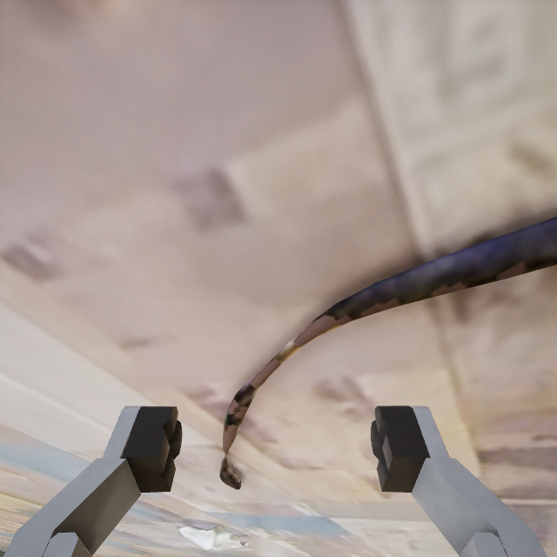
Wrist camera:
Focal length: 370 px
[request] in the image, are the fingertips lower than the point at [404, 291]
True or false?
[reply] true
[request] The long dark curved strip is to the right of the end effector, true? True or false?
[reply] true
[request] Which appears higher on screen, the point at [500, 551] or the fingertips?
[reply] the fingertips
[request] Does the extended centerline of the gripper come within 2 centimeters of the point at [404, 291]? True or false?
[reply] false
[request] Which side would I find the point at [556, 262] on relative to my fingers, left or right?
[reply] right
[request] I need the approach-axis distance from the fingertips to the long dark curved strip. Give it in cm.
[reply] 1.6
